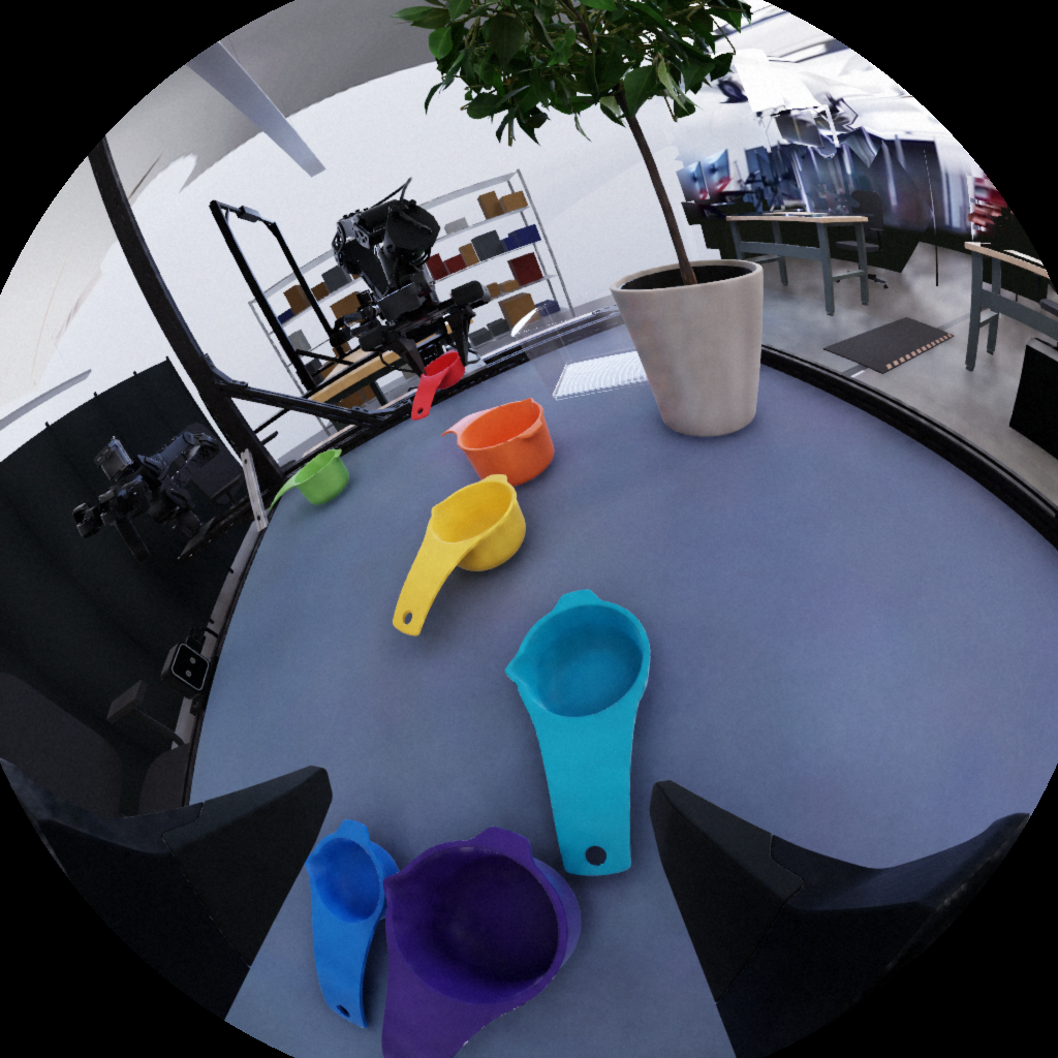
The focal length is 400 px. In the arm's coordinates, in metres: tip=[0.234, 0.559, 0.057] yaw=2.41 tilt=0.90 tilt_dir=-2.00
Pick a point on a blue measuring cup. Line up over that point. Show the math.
Blue measuring cup: pixel (353, 858)
Spot straight below the gripper: (570, 831)
Gap right in the picture ~ -0.129 m
Gap up in the picture ~ -0.022 m
Picture right, in the arm's axes = (cos(yaw), sin(yaw)) = (cos(2.41), sin(2.41)) = (-0.744, 0.668)
Picture up, in the arm's axes = (-sin(yaw), cos(yaw)) = (-0.668, -0.744)
Move = gap right * picture right + gap up * picture up = -0.129 * (-0.744, 0.668) + (-0.022) * (-0.668, -0.744) = (0.111, -0.070) m
Goal = tip + move = (0.234, 0.559) + (0.111, -0.070) = (0.345, 0.489) m
Length of the move = sqrt(0.111**2 + (-0.070)**2) = 0.131 m
Lined up before moving (within 0.02 m)? 0.131 >= 0.02, so no
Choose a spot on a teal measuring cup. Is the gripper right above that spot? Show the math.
Teal measuring cup: pixel (601, 648)
Spot straight below the gripper: (570, 831)
Gap right in the picture ~ 0.017 m
Gap up in the picture ~ 0.101 m
Picture right, in the arm's axes = (cos(yaw), sin(yaw)) = (cos(2.41), sin(2.41)) = (-0.744, 0.668)
Picture up, in the arm's axes = (-sin(yaw), cos(yaw)) = (-0.668, -0.744)
Move = gap right * picture right + gap up * picture up = 0.017 * (-0.744, 0.668) + 0.101 * (-0.668, -0.744) = (-0.080, -0.064) m
Goal = tip + move = (0.234, 0.559) + (-0.080, -0.064) = (0.154, 0.495) m
Length of the move = sqrt((-0.080)**2 + (-0.064)**2) = 0.102 m
Lined up (within 0.02 m)? 0.102 >= 0.02, so no
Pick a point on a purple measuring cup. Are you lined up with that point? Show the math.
Purple measuring cup: pixel (458, 969)
Spot straight below the gripper: (570, 831)
Gap right in the picture ~ -0.053 m
Gap up in the picture ~ -0.070 m
Picture right, in the arm's axes = (cos(yaw), sin(yaw)) = (cos(2.41), sin(2.41)) = (-0.744, 0.668)
Picture up, in the arm's axes = (-sin(yaw), cos(yaw)) = (-0.668, -0.744)
Move = gap right * picture right + gap up * picture up = -0.053 * (-0.744, 0.668) + (-0.070) * (-0.668, -0.744) = (0.086, 0.017) m
Goal = tip + move = (0.234, 0.559) + (0.086, 0.017) = (0.320, 0.576) m
Length of the move = sqrt(0.086**2 + 0.017**2) = 0.088 m
Lined up (within 0.02 m)? 0.088 >= 0.02, so no
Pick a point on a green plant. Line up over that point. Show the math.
Green plant: pixel (707, 365)
Spot straight below the gripper: (570, 831)
Gap right in the picture ~ 0.143 m
Gap up in the picture ~ 0.266 m
Picture right, in the arm's axes = (cos(yaw), sin(yaw)) = (cos(2.41), sin(2.41)) = (-0.744, 0.668)
Picture up, in the arm's axes = (-sin(yaw), cos(yaw)) = (-0.668, -0.744)
Move = gap right * picture right + gap up * picture up = 0.143 * (-0.744, 0.668) + 0.266 * (-0.668, -0.744) = (-0.284, -0.102) m
Goal = tip + move = (0.234, 0.559) + (-0.284, -0.102) = (-0.050, 0.457) m
Length of the move = sqrt((-0.284)**2 + (-0.102)**2) = 0.302 m
Lined up before moving (within 0.02 m)? 0.302 >= 0.02, so no
